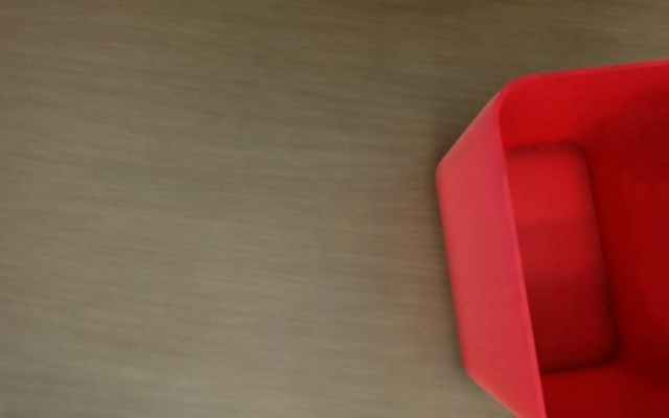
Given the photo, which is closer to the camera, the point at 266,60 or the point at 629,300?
the point at 629,300

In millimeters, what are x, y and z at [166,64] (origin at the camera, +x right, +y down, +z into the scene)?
(-94, -81, 328)

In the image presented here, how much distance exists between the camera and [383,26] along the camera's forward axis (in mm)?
336

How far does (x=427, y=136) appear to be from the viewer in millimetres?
330

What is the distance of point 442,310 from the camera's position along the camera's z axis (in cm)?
31.9

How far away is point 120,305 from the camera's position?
31.2 cm

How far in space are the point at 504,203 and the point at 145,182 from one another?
0.20 metres

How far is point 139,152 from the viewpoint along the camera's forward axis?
0.32 m

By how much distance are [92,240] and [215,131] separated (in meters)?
0.09

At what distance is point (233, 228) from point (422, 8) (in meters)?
0.17

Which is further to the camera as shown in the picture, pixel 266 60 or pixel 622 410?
pixel 266 60

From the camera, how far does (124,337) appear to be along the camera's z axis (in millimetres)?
310

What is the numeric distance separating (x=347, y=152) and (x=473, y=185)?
3.81 inches

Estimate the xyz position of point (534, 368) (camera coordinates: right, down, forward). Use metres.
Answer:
(0.068, 0.055, 0.201)

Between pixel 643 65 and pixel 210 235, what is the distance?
0.22 m

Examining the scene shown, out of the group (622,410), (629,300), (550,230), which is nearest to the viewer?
(622,410)

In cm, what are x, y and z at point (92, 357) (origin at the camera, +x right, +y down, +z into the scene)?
(-12.7, 7.8, 30.8)

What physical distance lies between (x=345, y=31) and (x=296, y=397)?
0.667 feet

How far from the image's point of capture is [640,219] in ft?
0.94

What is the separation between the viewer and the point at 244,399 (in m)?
0.31

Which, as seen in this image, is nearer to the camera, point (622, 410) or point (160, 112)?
point (622, 410)

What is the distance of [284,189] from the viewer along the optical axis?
12.71 inches

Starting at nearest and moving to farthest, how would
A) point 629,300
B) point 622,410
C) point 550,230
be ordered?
point 622,410 → point 629,300 → point 550,230
